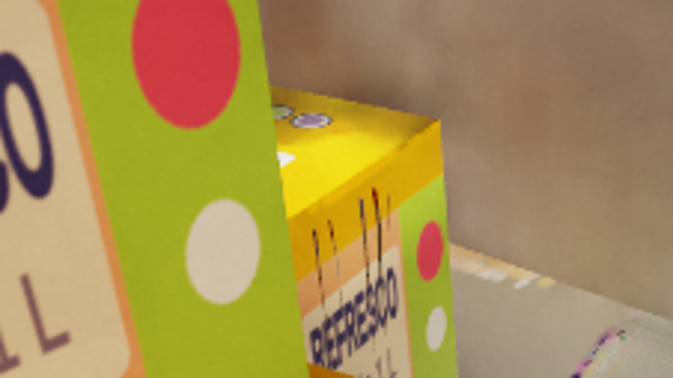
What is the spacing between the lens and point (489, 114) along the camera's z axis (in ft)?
1.299

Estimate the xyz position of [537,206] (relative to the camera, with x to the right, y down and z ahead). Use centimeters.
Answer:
(8.8, 0.8, 39.6)

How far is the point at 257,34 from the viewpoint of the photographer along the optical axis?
12.2 cm

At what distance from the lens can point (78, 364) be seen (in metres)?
0.120

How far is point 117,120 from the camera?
0.372 ft

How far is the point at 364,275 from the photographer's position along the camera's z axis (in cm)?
26.2

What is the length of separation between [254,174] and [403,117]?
160 millimetres

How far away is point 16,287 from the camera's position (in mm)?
112

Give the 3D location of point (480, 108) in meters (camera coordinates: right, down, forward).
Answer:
(0.063, -0.035, 0.398)

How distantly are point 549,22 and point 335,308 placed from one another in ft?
0.541

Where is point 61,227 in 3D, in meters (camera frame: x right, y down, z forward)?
(-0.033, 0.005, 0.113)

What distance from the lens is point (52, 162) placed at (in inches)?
4.32

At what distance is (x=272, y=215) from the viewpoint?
0.133 m

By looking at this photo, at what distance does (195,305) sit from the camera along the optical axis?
5.08 inches
